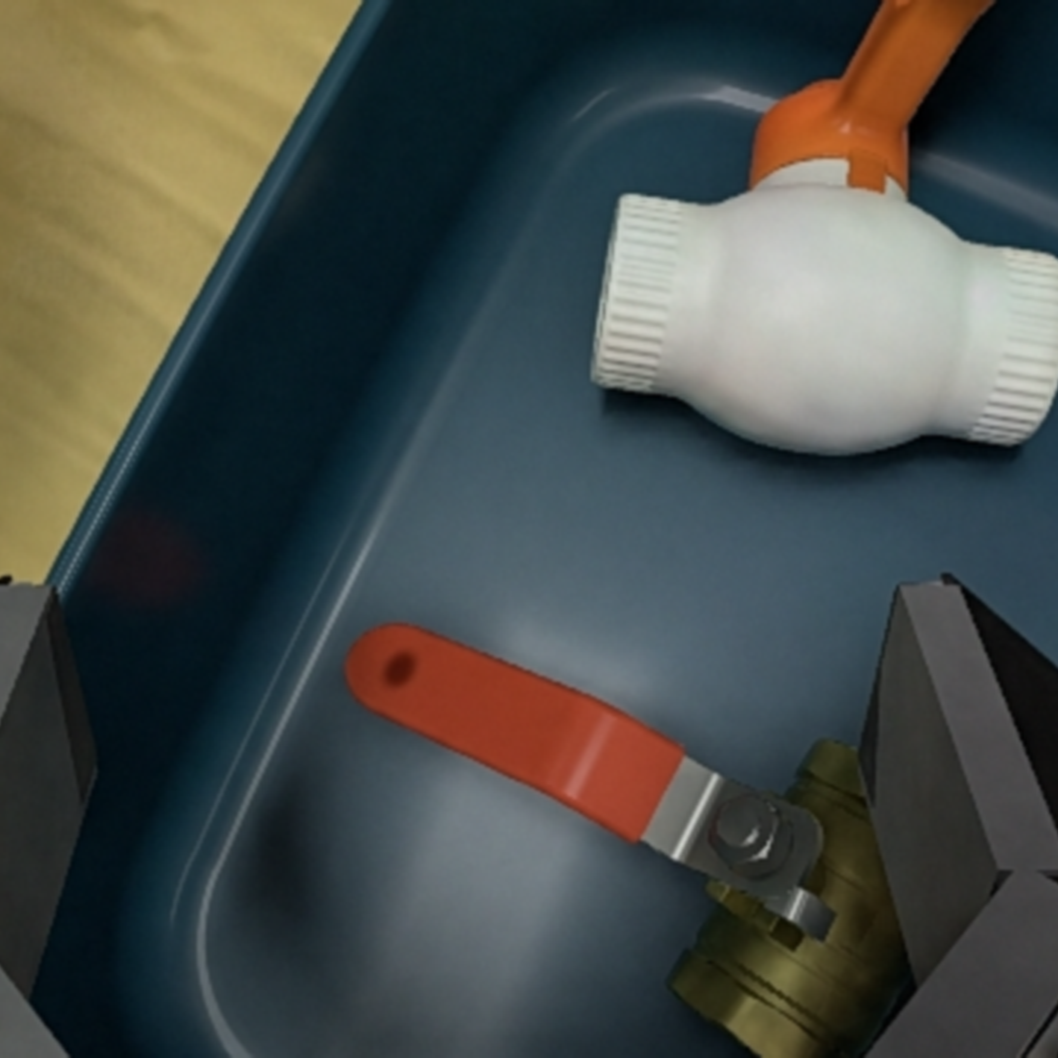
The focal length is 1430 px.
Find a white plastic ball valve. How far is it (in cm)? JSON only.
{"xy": [891, 310], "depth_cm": 21.8}
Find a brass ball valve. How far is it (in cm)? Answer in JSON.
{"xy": [777, 968], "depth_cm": 20.9}
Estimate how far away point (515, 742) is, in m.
0.222
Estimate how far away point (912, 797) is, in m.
0.140
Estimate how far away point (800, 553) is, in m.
0.254
